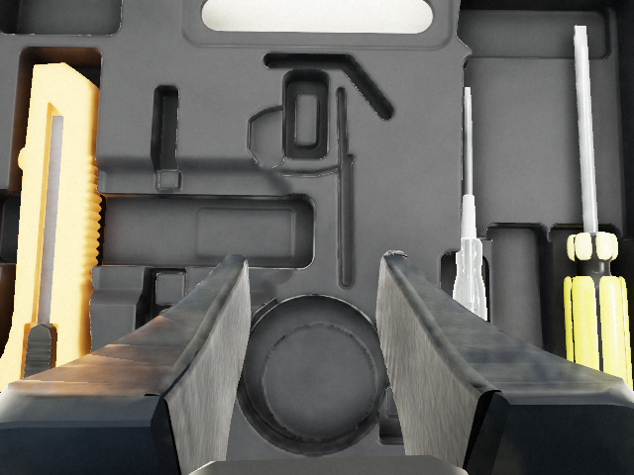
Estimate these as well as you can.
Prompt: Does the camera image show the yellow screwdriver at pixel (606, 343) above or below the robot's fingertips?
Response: below

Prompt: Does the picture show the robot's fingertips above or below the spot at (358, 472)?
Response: above

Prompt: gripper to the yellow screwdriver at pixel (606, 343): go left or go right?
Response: right

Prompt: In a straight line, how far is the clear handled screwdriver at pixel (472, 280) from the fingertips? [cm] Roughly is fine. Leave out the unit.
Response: 8

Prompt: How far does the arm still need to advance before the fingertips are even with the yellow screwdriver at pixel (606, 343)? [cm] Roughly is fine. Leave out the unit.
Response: 3

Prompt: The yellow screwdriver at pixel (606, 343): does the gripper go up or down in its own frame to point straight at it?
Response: down

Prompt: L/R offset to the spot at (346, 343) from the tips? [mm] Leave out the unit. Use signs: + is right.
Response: 13

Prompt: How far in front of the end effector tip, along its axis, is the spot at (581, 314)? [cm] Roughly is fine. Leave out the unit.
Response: 4

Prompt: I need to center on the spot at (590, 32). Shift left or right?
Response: right

